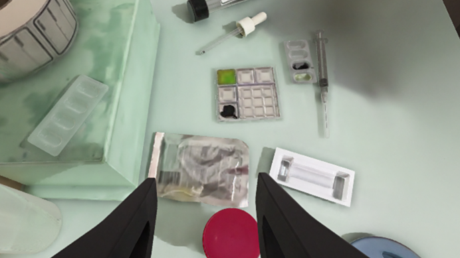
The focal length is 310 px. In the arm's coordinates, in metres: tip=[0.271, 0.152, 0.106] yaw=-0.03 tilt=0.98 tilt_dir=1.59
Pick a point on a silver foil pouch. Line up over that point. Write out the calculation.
Silver foil pouch: pixel (225, 175)
Where the gripper would land: (220, 229)
Error right in the picture: about 0.003 m
Error up in the picture: about 0.058 m
Picture right, in the arm's axes = (cos(yaw), sin(yaw)) = (cos(-0.03), sin(-0.03)) = (1.000, -0.030)
Picture up, in the arm's axes = (-sin(yaw), cos(yaw)) = (0.030, 1.000)
Move = error right * picture right + error up * picture up = 0.003 * (1.000, -0.030) + 0.058 * (0.030, 1.000) = (0.005, 0.058) m
Target = tip + move = (0.271, 0.152) + (0.005, 0.058) = (0.276, 0.210) m
Distance to move = sqrt(0.005^2 + 0.058^2) = 0.058 m
Already lined up (within 0.02 m)? 0.058 >= 0.02, so no
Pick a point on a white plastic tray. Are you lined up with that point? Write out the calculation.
White plastic tray: pixel (286, 161)
Where the gripper would land: (220, 229)
Error right in the picture: about 0.070 m
Error up in the picture: about 0.073 m
Picture right, in the arm's axes = (cos(yaw), sin(yaw)) = (cos(-0.03), sin(-0.03)) = (1.000, -0.030)
Picture up, in the arm's axes = (-sin(yaw), cos(yaw)) = (0.030, 1.000)
Move = error right * picture right + error up * picture up = 0.070 * (1.000, -0.030) + 0.073 * (0.030, 1.000) = (0.072, 0.071) m
Target = tip + move = (0.271, 0.152) + (0.072, 0.071) = (0.343, 0.223) m
Distance to move = sqrt(0.072^2 + 0.071^2) = 0.101 m
Lined up (within 0.02 m)? 0.101 >= 0.02, so no
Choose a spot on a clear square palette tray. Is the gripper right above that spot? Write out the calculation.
Clear square palette tray: pixel (239, 95)
Where the gripper would land: (220, 229)
Error right in the picture: about 0.021 m
Error up in the picture: about 0.157 m
Picture right, in the arm's axes = (cos(yaw), sin(yaw)) = (cos(-0.03), sin(-0.03)) = (1.000, -0.030)
Picture up, in the arm's axes = (-sin(yaw), cos(yaw)) = (0.030, 1.000)
Move = error right * picture right + error up * picture up = 0.021 * (1.000, -0.030) + 0.157 * (0.030, 1.000) = (0.026, 0.156) m
Target = tip + move = (0.271, 0.152) + (0.026, 0.156) = (0.297, 0.308) m
Distance to move = sqrt(0.026^2 + 0.156^2) = 0.158 m
Lined up (within 0.02 m)? 0.158 >= 0.02, so no
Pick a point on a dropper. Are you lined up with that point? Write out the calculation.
Dropper: pixel (244, 28)
Where the gripper would land: (220, 229)
Error right in the picture: about 0.030 m
Error up in the picture: about 0.245 m
Picture right, in the arm's axes = (cos(yaw), sin(yaw)) = (cos(-0.03), sin(-0.03)) = (1.000, -0.030)
Picture up, in the arm's axes = (-sin(yaw), cos(yaw)) = (0.030, 1.000)
Move = error right * picture right + error up * picture up = 0.030 * (1.000, -0.030) + 0.245 * (0.030, 1.000) = (0.037, 0.244) m
Target = tip + move = (0.271, 0.152) + (0.037, 0.244) = (0.308, 0.396) m
Distance to move = sqrt(0.037^2 + 0.244^2) = 0.247 m
Lined up (within 0.02 m)? 0.247 >= 0.02, so no
